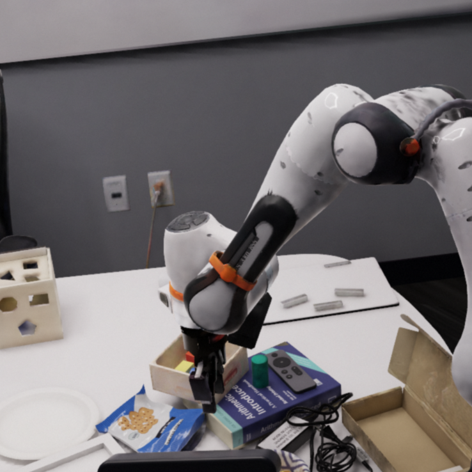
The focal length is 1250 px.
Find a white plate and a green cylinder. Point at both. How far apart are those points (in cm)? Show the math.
White plate: at (29, 423), depth ~ 233.9 cm
Green cylinder: at (257, 361), depth ~ 226.6 cm
Offset in the image plane ~ 43.8 cm
Depth offset = 233.9 - 226.6 = 7.3 cm
Distance = sqrt(offset in the image plane**2 + depth offset**2) = sqrt(43.8**2 + 7.3**2) = 44.4 cm
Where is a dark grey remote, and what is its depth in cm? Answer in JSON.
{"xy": [292, 373], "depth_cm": 230.7}
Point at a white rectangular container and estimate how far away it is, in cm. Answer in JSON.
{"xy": [78, 467], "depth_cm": 220.1}
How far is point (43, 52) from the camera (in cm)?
352.3
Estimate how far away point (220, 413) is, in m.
2.236
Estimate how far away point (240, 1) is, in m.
3.495
